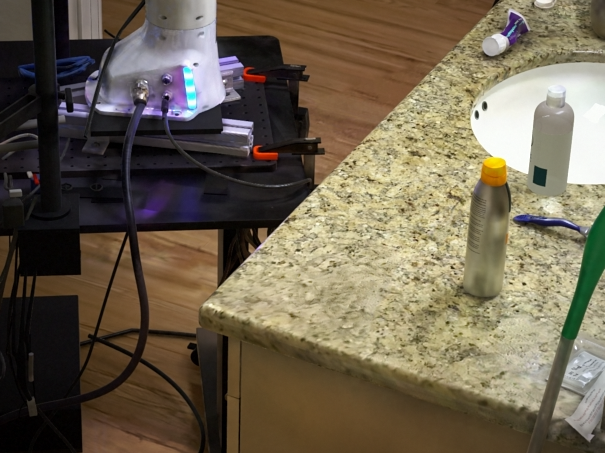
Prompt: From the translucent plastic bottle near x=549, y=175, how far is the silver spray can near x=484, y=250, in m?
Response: About 0.29m apart.

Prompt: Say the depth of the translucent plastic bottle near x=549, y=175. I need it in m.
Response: Approximately 2.87m.

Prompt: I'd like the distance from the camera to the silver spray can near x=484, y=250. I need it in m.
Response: 2.62m.

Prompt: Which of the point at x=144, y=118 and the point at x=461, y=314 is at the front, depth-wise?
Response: The point at x=461, y=314 sits closer.

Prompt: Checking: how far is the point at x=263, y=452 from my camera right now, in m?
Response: 2.75m or so.

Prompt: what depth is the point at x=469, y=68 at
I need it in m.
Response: It's 3.21m away.

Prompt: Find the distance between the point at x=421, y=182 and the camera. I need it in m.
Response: About 2.91m from the camera.

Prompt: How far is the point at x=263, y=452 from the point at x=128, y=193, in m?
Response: That's roughly 0.48m.

